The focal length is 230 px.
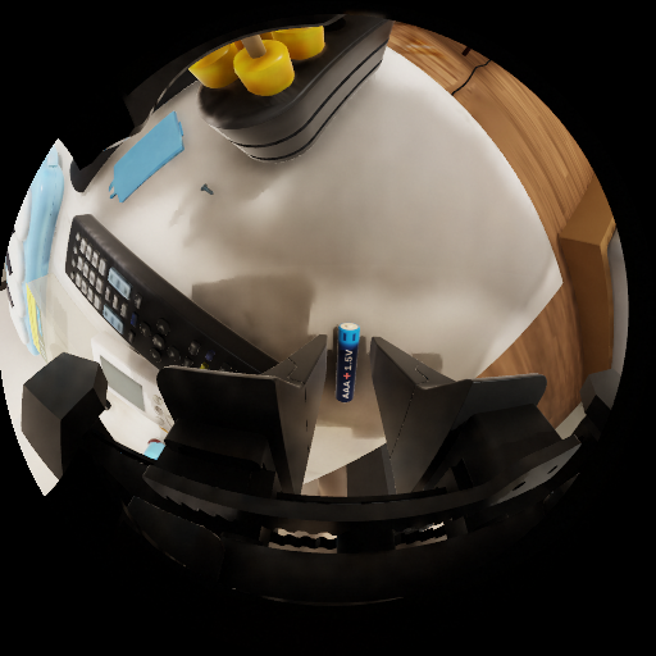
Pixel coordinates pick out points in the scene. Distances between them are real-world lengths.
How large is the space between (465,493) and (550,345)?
1.63m

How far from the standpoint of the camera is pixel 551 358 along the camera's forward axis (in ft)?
3.17

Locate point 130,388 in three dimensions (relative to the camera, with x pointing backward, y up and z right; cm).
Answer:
(-12.3, -4.7, -15.2)

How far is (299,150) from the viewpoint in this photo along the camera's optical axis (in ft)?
0.26

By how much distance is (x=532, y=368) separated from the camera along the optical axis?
99.6 centimetres

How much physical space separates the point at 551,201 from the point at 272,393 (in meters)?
1.41

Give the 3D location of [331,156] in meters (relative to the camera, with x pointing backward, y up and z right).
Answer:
(-0.085, 0.079, 0.001)

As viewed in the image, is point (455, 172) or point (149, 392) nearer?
point (455, 172)

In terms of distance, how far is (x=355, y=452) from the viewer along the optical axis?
0.16 metres

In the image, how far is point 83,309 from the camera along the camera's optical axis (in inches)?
4.66

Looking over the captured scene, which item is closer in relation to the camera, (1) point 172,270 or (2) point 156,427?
(1) point 172,270

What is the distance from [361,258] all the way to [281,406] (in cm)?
8.4

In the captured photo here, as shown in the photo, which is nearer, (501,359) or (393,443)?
(393,443)

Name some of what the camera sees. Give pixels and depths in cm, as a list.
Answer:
- black tv remote (105,286): 9.0 cm
- blue battery cover (154,149): 7.5 cm

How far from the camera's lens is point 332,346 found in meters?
0.12

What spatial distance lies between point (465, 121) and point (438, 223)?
0.221ft

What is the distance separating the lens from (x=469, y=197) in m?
0.09

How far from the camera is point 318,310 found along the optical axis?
11.6 cm
